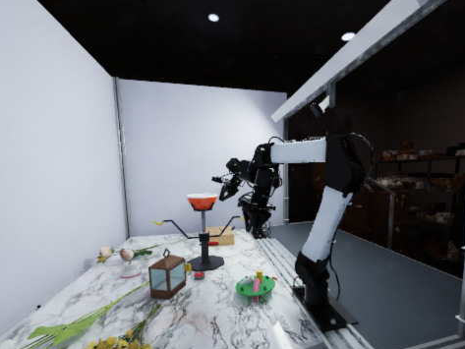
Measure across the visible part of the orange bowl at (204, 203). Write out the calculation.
Actual span ≈ 10.5 cm
Edge pixels: (187, 201), (216, 201)
Span in the image = 216 - 187 = 29 px
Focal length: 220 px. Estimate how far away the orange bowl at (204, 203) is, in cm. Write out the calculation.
Depth = focal length × actual span / span in the image = 220 × 10.5 / 29 = 79.7 cm
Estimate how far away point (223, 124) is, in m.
1.477
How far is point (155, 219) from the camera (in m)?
1.438
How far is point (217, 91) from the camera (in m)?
1.446
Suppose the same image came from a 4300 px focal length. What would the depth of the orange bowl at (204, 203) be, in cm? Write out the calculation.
Depth = focal length × actual span / span in the image = 4300 × 10.5 / 29 = 1556.9 cm
